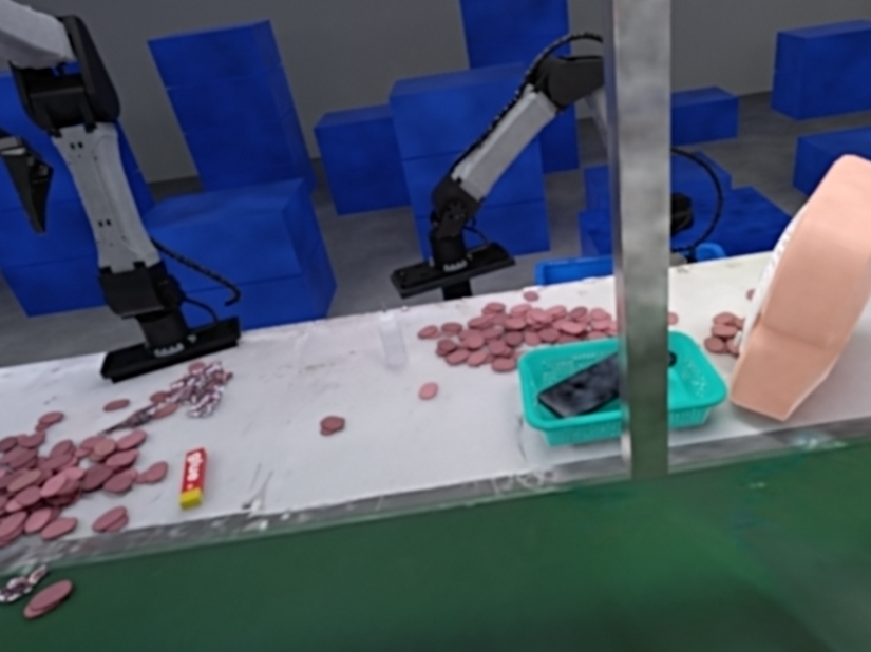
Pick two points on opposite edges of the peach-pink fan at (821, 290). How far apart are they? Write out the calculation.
Actual size ≈ 10.4 cm
Opposite edges: (766, 263), (863, 311)
Size in the image = √((863 − 766)² + (311 − 263)²) = 108 px
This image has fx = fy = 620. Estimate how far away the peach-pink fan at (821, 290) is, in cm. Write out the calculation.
Depth = focal length × actual size / size in the image = 620 × 10.4 / 108 = 59.7 cm
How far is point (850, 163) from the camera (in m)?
0.650
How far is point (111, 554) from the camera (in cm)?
63.7
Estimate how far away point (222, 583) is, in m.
0.588
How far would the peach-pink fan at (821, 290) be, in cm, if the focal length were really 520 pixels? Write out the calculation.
Depth = focal length × actual size / size in the image = 520 × 10.4 / 108 = 50.1 cm
